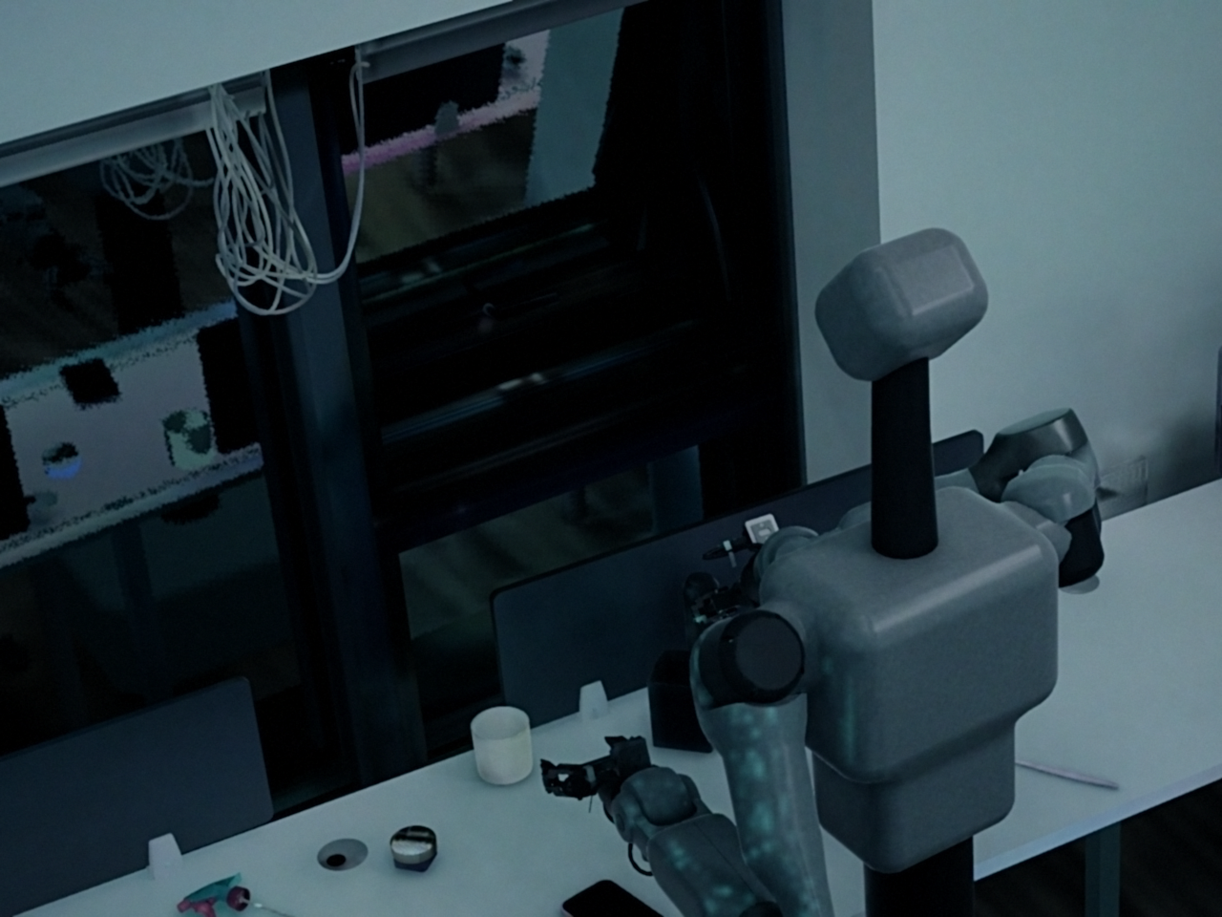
The estimated width of the white cup is 0.08 metres.
Going straight from the grey divider panel located at <136, 768> to the white cup located at <497, 725> covers 0.52 metres.
From where the picture was taken, the grey divider panel located at <136, 768> is about 3.40 metres away.
